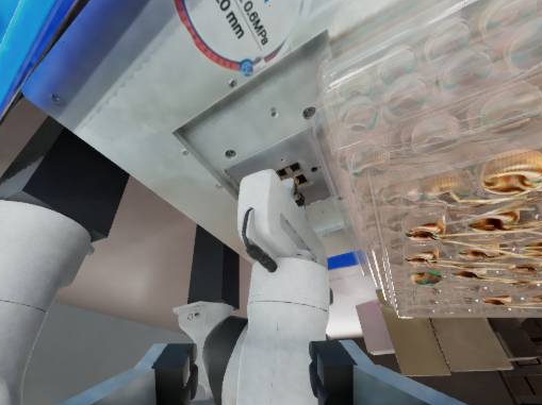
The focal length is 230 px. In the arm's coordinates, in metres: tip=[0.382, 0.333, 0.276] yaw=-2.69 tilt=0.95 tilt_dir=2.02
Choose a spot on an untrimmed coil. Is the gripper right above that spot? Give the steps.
Untrimmed coil: at (436, 228)
Where the gripper would land: (245, 72)
Offset right in the picture ~ 0.110 m
Offset up in the picture ~ -0.019 m
Picture right, in the arm's axes = (cos(yaw), sin(yaw)) = (cos(-2.69), sin(-2.69)) = (-0.900, -0.436)
Picture up, in the arm's axes = (-sin(yaw), cos(yaw)) = (0.436, -0.900)
Move = offset right * picture right + offset up * picture up = 0.110 * (-0.900, -0.436) + (-0.019) * (0.436, -0.900) = (-0.107, -0.031) m
Goal = tip + move = (0.382, 0.333) + (-0.107, -0.031) = (0.275, 0.302) m
Length of the move = sqrt((-0.107)**2 + (-0.031)**2) = 0.111 m
Lined up (within 0.02 m)? 0.111 >= 0.02, so no
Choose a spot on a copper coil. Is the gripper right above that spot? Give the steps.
Copper coil: at (471, 275)
Where the gripper would land: (245, 72)
Offset right in the picture ~ 0.173 m
Offset up in the picture ~ -0.079 m
Picture right, in the arm's axes = (cos(yaw), sin(yaw)) = (cos(-2.69), sin(-2.69)) = (-0.900, -0.436)
Picture up, in the arm's axes = (-sin(yaw), cos(yaw)) = (0.436, -0.900)
Move = offset right * picture right + offset up * picture up = 0.173 * (-0.900, -0.436) + (-0.079) * (0.436, -0.900) = (-0.190, -0.004) m
Goal = tip + move = (0.382, 0.333) + (-0.190, -0.004) = (0.192, 0.329) m
Length of the move = sqrt((-0.190)**2 + (-0.004)**2) = 0.190 m
Lined up (within 0.02 m)? 0.190 >= 0.02, so no
